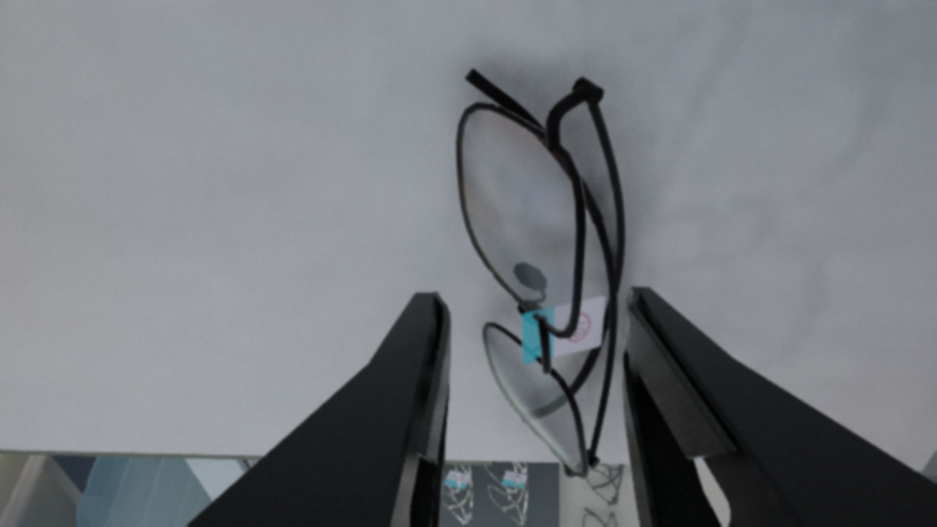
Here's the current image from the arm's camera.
The spectacles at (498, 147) lie ahead of the gripper tips, along the gripper axis, by 1.0 inches.
The hand is nearer to either the surface at (205, 69) or the surface at (16, 315), and that one is the surface at (205, 69).
The gap from the gripper tips to the surface at (116, 426) is around 7.1 inches.
With respect to the gripper tips, the lateral displacement of the spectacles is 0.3 inches left.
